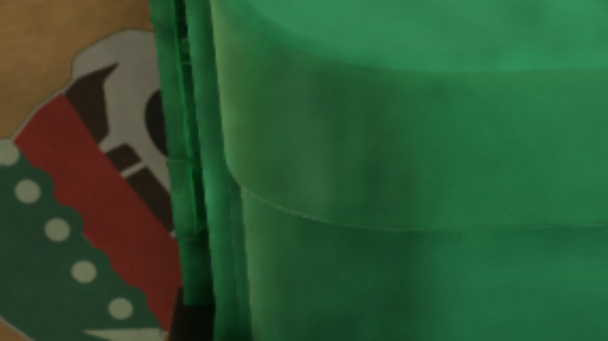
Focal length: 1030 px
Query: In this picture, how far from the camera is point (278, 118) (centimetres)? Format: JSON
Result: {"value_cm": 10.2}
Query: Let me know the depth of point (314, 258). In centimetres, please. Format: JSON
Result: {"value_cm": 10.6}
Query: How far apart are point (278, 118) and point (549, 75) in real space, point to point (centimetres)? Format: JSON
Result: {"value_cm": 2.6}
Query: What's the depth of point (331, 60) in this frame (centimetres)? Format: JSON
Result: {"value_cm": 9.6}
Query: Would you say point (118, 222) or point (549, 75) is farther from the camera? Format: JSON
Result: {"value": "point (118, 222)"}
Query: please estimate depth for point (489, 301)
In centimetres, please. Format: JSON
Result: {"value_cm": 10.2}
